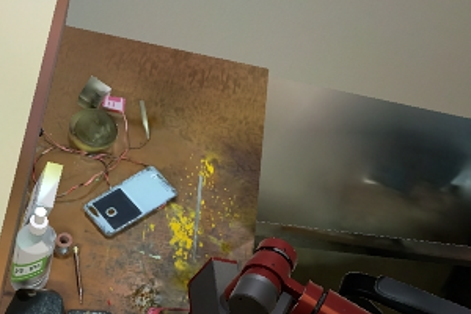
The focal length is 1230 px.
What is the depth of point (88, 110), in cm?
211.8
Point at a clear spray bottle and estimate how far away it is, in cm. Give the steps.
Pixel: (36, 253)
Endpoints: (14, 254), (51, 260)
Size in the image = √((51 − 14)² + (260 − 254)²) = 37 px
Real size ≈ 5.7 cm
Distance = focal length × real size ÷ size in the image = 1230 × 5.7 ÷ 37 = 189.5 cm
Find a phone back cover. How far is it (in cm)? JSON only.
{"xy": [138, 197], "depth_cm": 205.4}
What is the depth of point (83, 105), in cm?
215.6
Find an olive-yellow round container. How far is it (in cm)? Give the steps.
Pixel: (90, 138)
Endpoints: (69, 130), (117, 130)
Size in the image = 117 − 69 = 48 px
Real size ≈ 8.1 cm
Distance = focal length × real size ÷ size in the image = 1230 × 8.1 ÷ 48 = 207.6 cm
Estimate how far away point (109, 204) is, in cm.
203.4
